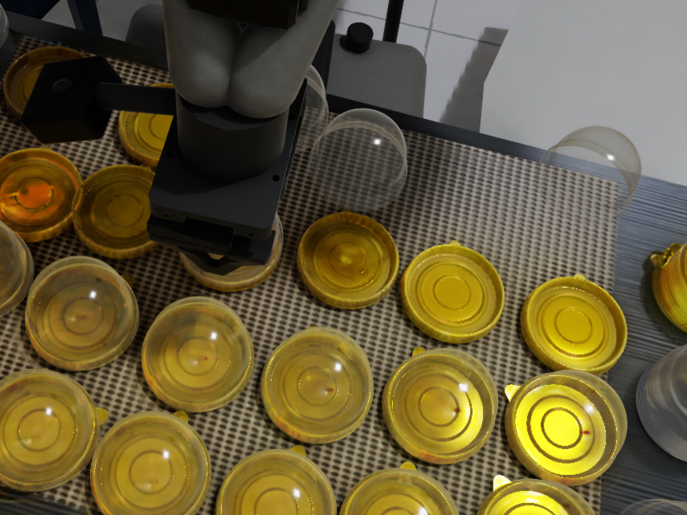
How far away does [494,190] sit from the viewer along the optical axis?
60.6 cm

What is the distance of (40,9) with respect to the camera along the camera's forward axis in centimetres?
97.4

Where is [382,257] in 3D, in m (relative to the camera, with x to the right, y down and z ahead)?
(0.026, 0.000, 0.564)

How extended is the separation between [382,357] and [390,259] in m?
0.069

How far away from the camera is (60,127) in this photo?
42.4 cm

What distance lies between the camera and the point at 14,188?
0.544 metres

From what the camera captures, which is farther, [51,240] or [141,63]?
[141,63]

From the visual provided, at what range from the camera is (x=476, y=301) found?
55.7 centimetres

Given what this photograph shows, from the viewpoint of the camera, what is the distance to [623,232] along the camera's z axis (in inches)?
23.87

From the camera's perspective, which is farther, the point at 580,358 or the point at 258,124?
the point at 580,358

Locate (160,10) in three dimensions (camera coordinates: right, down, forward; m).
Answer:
(-0.282, -0.380, 1.277)

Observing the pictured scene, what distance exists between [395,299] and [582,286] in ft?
0.414

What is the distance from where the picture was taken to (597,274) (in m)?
0.587

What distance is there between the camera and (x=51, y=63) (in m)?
0.442

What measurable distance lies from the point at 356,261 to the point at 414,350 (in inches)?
2.77

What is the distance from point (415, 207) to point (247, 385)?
17.5 centimetres

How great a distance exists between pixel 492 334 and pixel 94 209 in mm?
274

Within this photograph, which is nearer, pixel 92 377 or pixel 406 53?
pixel 92 377

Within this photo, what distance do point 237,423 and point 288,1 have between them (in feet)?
0.852

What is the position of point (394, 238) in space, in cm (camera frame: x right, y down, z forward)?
(3.4, -1.3, 57.6)

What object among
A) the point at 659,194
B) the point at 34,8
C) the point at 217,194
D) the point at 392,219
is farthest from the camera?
the point at 34,8

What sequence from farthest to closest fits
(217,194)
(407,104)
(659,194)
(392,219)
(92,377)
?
(407,104) → (659,194) → (392,219) → (92,377) → (217,194)

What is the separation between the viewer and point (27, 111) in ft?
1.402
